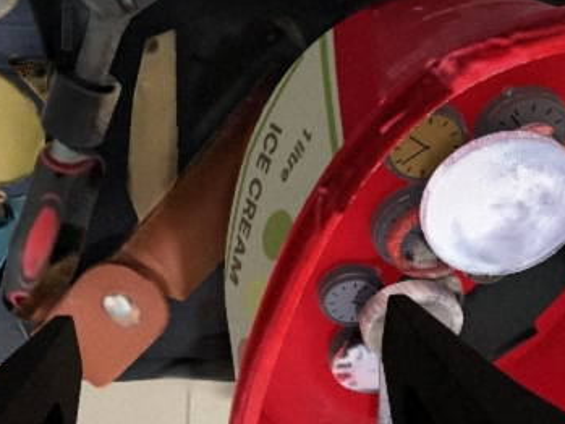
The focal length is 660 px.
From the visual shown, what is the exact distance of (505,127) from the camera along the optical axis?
0.633 ft

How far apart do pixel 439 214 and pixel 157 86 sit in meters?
0.090

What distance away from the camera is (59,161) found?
0.187 m

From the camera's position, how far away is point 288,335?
0.246m

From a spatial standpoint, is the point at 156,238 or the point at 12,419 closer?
the point at 12,419

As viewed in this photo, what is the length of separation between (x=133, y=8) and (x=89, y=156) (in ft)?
0.164

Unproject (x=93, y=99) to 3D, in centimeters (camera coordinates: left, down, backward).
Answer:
(5.2, -3.1, -17.4)

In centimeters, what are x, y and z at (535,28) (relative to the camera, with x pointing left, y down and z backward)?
(-4.8, -3.5, -12.9)

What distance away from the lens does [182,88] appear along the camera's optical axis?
0.198 meters

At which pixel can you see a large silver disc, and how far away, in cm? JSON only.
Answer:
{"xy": [475, 217], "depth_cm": 19.4}

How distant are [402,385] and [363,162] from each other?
0.051 meters

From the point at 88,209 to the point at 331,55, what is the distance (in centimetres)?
8.7

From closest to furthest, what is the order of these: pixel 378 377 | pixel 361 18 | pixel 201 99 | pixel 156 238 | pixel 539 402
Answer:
pixel 539 402 < pixel 361 18 < pixel 201 99 < pixel 156 238 < pixel 378 377

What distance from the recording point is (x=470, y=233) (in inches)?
7.74

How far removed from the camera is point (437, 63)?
13.3cm

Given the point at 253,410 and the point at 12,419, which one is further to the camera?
the point at 253,410

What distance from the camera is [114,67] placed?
0.192 metres

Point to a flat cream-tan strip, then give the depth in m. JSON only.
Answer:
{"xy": [157, 86], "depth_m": 0.193}

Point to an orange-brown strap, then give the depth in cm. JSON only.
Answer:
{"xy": [183, 245], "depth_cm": 22.4}

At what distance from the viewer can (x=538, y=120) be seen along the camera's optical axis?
19.3 cm
